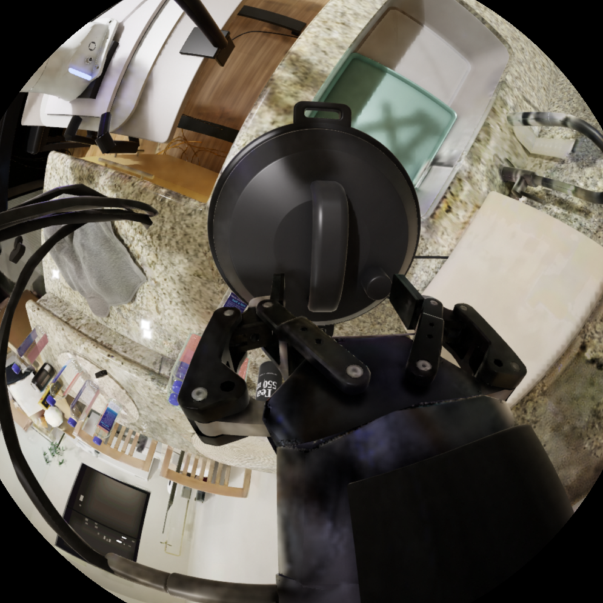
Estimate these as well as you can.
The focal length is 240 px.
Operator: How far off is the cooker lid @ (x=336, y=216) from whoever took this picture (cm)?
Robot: ~18.2 cm
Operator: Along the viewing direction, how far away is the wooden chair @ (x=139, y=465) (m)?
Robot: ~0.824 m
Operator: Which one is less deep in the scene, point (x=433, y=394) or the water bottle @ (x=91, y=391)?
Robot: Point (x=433, y=394)
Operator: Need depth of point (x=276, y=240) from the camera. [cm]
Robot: ~23.3 cm
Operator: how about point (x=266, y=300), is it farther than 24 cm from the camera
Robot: Nope
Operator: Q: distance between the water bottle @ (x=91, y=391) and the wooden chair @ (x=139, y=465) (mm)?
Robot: ~629 mm
